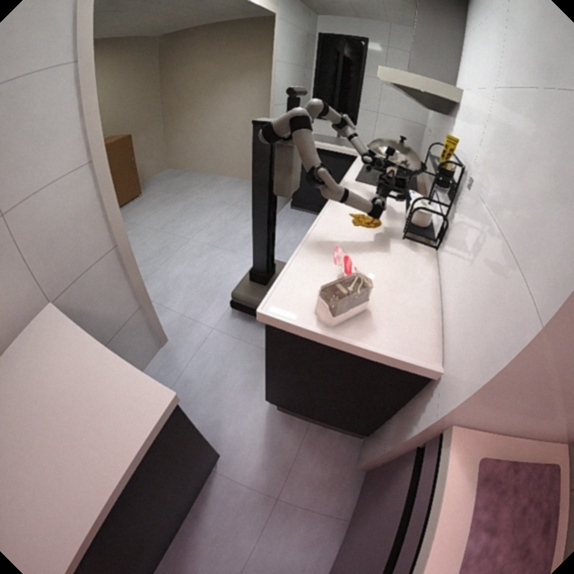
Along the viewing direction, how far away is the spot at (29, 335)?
62.8 centimeters.
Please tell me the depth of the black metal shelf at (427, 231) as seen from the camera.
118.8 centimeters.
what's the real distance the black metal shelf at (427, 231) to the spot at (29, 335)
175.7 centimeters.
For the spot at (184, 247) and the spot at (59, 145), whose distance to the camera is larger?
The spot at (184, 247).
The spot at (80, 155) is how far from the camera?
69.3 centimeters.
